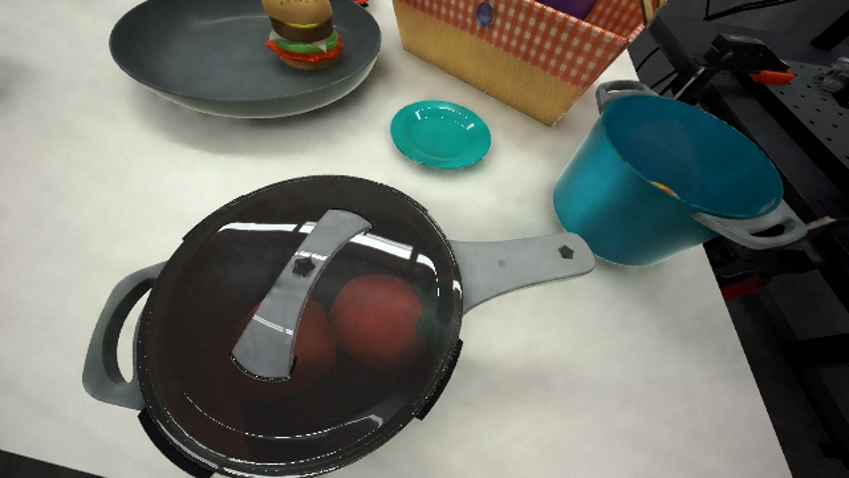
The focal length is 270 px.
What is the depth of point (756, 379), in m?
0.965
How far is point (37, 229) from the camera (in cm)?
18.6
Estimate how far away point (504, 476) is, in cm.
14.5
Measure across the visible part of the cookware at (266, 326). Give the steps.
Real size ≈ 10.7 cm
Edges: (139, 326), (461, 326)
Size in the image = 461 - 139 = 322 px
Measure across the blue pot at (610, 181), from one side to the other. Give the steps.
Real size ≈ 11.7 cm
Edges: (655, 264), (720, 119)
Size in the image = √((720 - 655)² + (264 - 119)²) = 159 px
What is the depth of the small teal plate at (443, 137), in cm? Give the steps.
Real size ≈ 9.9 cm
Edges: (391, 122), (489, 146)
Size in the image = √((489 - 391)² + (146 - 122)²) = 101 px
Distance = focal length · real size / size in the image = 270 · 9.9 / 101 = 26.5 cm
